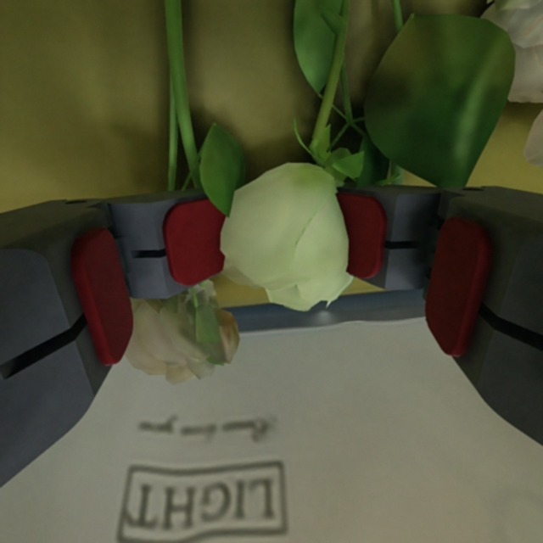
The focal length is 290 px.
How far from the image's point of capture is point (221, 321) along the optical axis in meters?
0.159

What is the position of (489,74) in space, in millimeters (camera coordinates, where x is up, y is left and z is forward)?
(64, -71, 94)

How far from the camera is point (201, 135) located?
5.13 inches

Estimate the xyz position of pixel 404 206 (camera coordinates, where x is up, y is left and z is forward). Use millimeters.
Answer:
(21, -43, 93)

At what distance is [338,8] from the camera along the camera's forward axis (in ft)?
0.312

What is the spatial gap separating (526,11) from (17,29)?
0.168 metres

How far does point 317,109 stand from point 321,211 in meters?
0.052

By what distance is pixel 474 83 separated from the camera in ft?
0.311

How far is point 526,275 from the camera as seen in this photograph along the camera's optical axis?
0.048 m

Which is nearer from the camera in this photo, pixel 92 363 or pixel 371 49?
pixel 92 363

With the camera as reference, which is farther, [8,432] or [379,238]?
[379,238]

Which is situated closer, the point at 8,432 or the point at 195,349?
the point at 8,432

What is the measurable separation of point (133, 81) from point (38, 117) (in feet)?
0.146

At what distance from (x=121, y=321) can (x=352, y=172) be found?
0.299 feet

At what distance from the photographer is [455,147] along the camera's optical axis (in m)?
0.103

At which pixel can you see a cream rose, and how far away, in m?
(286,229), 0.107 m

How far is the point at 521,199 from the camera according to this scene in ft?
0.221

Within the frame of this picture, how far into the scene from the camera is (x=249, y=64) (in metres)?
0.113
